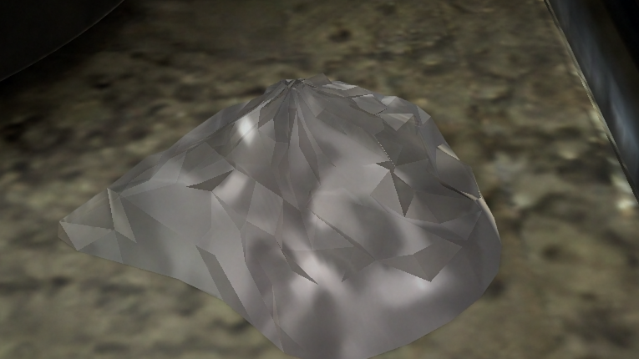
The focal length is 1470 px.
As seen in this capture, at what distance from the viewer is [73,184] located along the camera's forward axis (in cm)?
28.2

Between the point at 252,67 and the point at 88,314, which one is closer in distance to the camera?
the point at 88,314

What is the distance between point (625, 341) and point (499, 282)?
0.081 feet

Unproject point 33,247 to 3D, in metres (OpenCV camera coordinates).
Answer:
(-0.052, 0.012, 0.267)

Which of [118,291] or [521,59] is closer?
[118,291]

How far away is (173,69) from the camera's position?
0.312m

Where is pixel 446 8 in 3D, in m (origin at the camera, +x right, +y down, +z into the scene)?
(0.028, -0.038, 0.327)

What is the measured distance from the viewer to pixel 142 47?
0.320m

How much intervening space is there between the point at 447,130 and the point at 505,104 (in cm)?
1.5

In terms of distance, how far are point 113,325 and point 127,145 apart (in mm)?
52

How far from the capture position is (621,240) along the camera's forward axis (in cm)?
26.0

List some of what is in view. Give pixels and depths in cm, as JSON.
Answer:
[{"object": "crumpled grey wrap", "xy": [270, 185], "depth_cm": 25.0}]

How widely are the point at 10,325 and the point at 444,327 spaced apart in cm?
7.4

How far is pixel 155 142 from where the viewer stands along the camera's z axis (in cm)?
29.1

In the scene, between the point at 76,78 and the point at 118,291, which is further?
the point at 76,78

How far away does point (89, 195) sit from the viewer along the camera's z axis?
0.914 ft

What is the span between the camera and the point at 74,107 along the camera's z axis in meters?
0.303

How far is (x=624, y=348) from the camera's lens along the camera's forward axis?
239 millimetres
